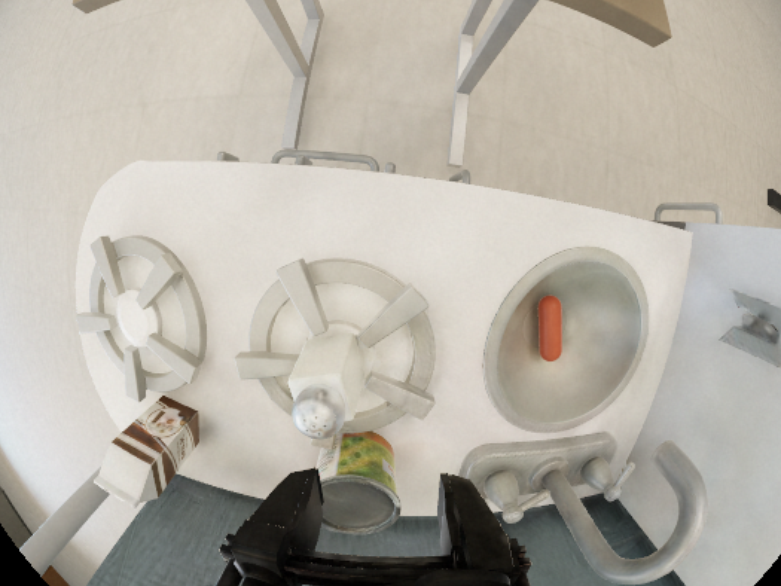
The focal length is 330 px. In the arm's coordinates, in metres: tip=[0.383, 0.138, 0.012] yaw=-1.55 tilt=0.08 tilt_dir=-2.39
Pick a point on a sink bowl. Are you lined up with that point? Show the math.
Sink bowl: pixel (576, 397)
Going straight down, the gripper lands at: (380, 389)
Gap right in the picture ≈ 0.179 m
Gap up in the picture ≈ -0.051 m
Picture right, in the arm's axes = (cos(yaw), sin(yaw)) = (cos(-1.55), sin(-1.55)) = (0.021, -1.000)
Picture up, in the arm's axes = (-sin(yaw), cos(yaw)) = (1.000, 0.021)
Move = gap right * picture right + gap up * picture up = 0.179 * (0.021, -1.000) + (-0.051) * (1.000, 0.021) = (-0.047, -0.180) m
Target = tip + move = (0.383, 0.138) + (-0.047, -0.180) = (0.336, -0.042) m
Length of the move = sqrt((-0.047)^2 + (-0.180)^2) = 0.186 m
Lined up (within 0.02 m)? 0.186 >= 0.02, so no
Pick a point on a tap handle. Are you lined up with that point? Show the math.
Tap handle: pixel (505, 485)
Going straight down, the gripper lands at: (380, 389)
Gap right in the picture ≈ 0.095 m
Gap up in the picture ≈ -0.094 m
Picture right, in the arm's axes = (cos(yaw), sin(yaw)) = (cos(-1.55), sin(-1.55)) = (0.021, -1.000)
Picture up, in the arm's axes = (-sin(yaw), cos(yaw)) = (1.000, 0.021)
Move = gap right * picture right + gap up * picture up = 0.095 * (0.021, -1.000) + (-0.094) * (1.000, 0.021) = (-0.092, -0.097) m
Target = tip + move = (0.383, 0.138) + (-0.092, -0.097) = (0.291, 0.041) m
Length of the move = sqrt((-0.092)^2 + (-0.097)^2) = 0.134 m
Lined up (within 0.02 m)? 0.134 >= 0.02, so no
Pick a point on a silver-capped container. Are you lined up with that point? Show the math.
Silver-capped container: pixel (323, 365)
Going straight down, the gripper lands at: (380, 389)
Gap right in the picture ≈ -0.029 m
Gap up in the picture ≈ 0.033 m
Picture right, in the arm's axes = (cos(yaw), sin(yaw)) = (cos(-1.55), sin(-1.55)) = (0.021, -1.000)
Picture up, in the arm's axes = (-sin(yaw), cos(yaw)) = (1.000, 0.021)
Move = gap right * picture right + gap up * picture up = -0.029 * (0.021, -1.000) + 0.033 * (1.000, 0.021) = (0.032, 0.030) m
Target = tip + move = (0.383, 0.138) + (0.032, 0.030) = (0.415, 0.168) m
Length of the move = sqrt(0.032^2 + 0.030^2) = 0.044 m
Lined up (within 0.02 m)? 0.044 >= 0.02, so no
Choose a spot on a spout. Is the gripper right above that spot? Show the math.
Spout: pixel (557, 482)
Going straight down, the gripper lands at: (380, 389)
Gap right in the picture ≈ 0.142 m
Gap up in the picture ≈ -0.100 m
Picture right, in the arm's axes = (cos(yaw), sin(yaw)) = (cos(-1.55), sin(-1.55)) = (0.021, -1.000)
Picture up, in the arm's axes = (-sin(yaw), cos(yaw)) = (1.000, 0.021)
Move = gap right * picture right + gap up * picture up = 0.142 * (0.021, -1.000) + (-0.100) * (1.000, 0.021) = (-0.097, -0.144) m
Target = tip + move = (0.383, 0.138) + (-0.097, -0.144) = (0.286, -0.006) m
Length of the move = sqrt((-0.097)^2 + (-0.144)^2) = 0.174 m
Lined up (within 0.02 m)? 0.174 >= 0.02, so no
